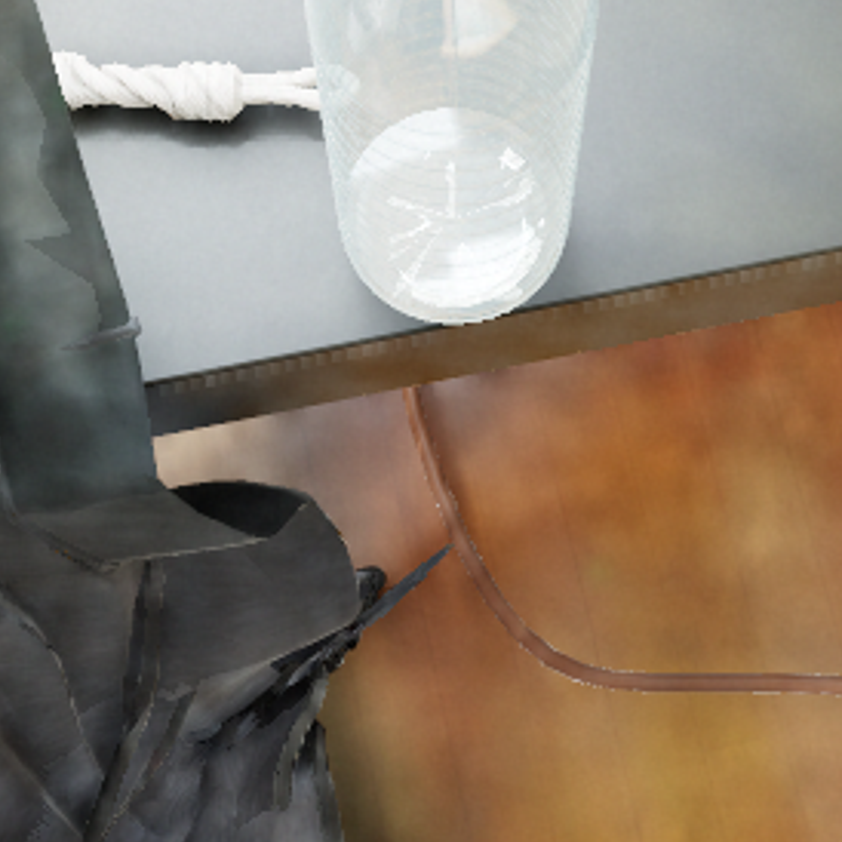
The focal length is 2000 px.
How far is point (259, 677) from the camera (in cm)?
87.6
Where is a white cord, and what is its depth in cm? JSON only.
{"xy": [182, 93], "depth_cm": 53.6}
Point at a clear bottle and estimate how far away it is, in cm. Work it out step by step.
Pixel: (477, 149)
Edges: (317, 82), (589, 82)
Size in the image = 589 - 317 = 272 px
True size ≈ 5.8 cm
Depth = focal length × true size / size in the image = 2000 × 5.8 / 272 = 42.6 cm
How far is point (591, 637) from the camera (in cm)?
96.7
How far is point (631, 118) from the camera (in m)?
0.554
